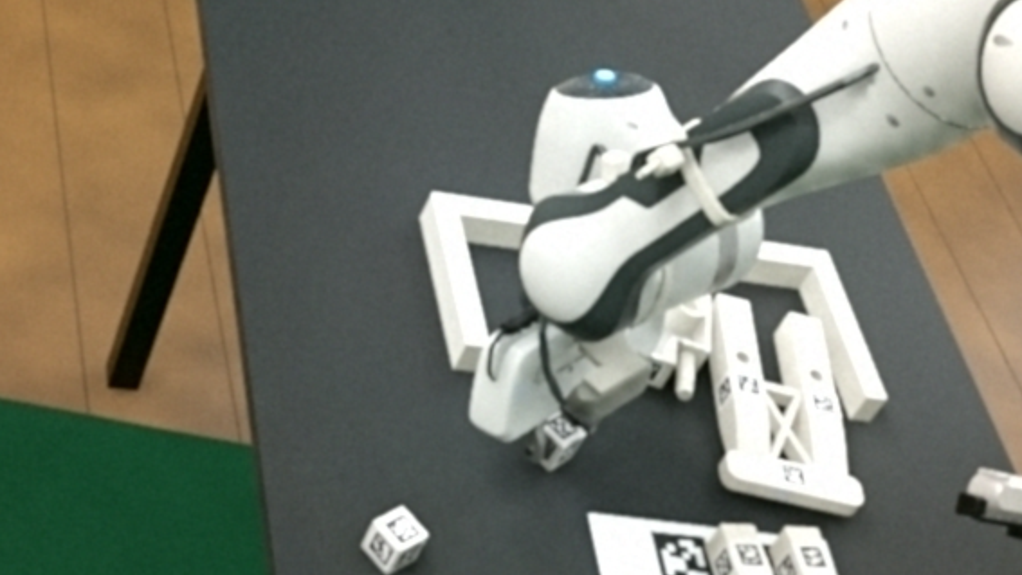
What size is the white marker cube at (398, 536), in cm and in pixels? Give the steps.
Actual span ≈ 4.0 cm
Edge pixels: (373, 558), (416, 521)
Span in the image = √((416 − 373)² + (558 − 521)²) = 57 px
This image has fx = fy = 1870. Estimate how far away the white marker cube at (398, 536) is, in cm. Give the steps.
Depth = focal length × actual span / span in the image = 1870 × 4.0 / 57 = 131.2 cm
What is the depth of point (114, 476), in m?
2.237
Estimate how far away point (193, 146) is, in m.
2.054
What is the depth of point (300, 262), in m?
1.516
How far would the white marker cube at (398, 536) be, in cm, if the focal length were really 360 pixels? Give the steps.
Depth = focal length × actual span / span in the image = 360 × 4.0 / 57 = 25.3 cm
